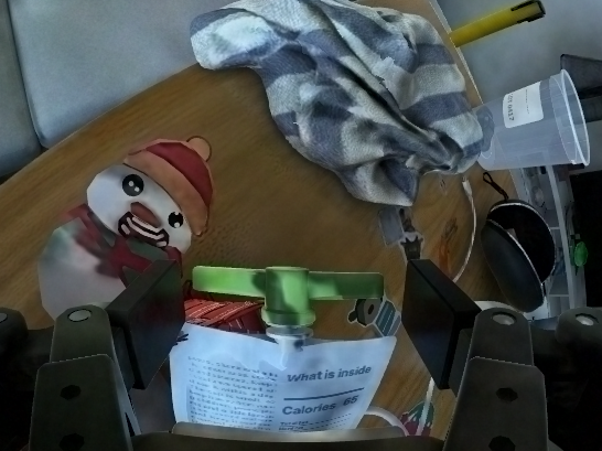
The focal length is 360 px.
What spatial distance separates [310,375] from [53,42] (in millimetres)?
801

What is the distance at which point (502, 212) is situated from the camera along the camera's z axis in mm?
410

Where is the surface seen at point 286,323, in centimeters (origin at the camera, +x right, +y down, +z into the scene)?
(-0.4, 2.9, 10.3)

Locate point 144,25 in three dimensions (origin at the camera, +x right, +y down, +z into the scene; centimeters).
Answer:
(-35.0, -44.7, 67.1)

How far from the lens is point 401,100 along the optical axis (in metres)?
0.239

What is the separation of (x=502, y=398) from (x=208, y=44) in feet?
0.763

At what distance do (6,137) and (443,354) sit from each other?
76.8 cm

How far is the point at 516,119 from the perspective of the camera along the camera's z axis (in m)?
0.346

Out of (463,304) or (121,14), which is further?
(121,14)

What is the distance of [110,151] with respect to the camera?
178 mm

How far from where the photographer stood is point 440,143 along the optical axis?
0.834 feet

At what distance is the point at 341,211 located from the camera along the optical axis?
27.2 centimetres

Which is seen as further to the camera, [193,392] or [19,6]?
[19,6]

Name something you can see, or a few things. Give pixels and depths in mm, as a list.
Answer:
- white charging cable (465, 185): 379 mm
- translucent container (540, 110): 318 mm
- open black case (536, 251): 433 mm

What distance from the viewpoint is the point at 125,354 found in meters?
0.069

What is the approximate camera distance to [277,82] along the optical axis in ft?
0.751

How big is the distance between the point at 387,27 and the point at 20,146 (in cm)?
68.8

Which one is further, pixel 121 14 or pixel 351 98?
pixel 121 14
